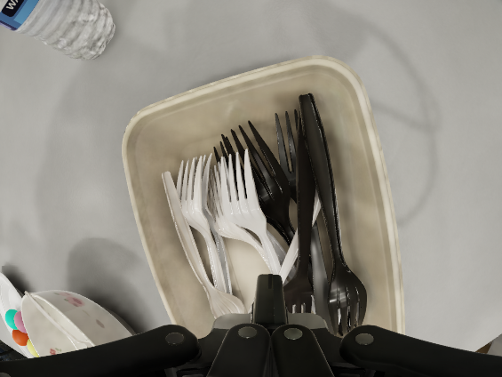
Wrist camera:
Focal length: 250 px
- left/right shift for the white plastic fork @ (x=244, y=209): 0.6 in left
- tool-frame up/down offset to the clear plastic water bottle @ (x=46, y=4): 6.9 in up
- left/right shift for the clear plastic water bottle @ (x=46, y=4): 6.7 in left
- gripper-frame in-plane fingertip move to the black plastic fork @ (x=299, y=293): 0.8 in right, then 1.4 in down
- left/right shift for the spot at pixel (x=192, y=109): 1.9 in left
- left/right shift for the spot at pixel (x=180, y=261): 2.4 in left
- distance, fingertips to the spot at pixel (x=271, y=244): 2.4 in
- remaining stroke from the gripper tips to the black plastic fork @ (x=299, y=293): 2.4 in
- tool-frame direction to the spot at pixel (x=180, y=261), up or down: down
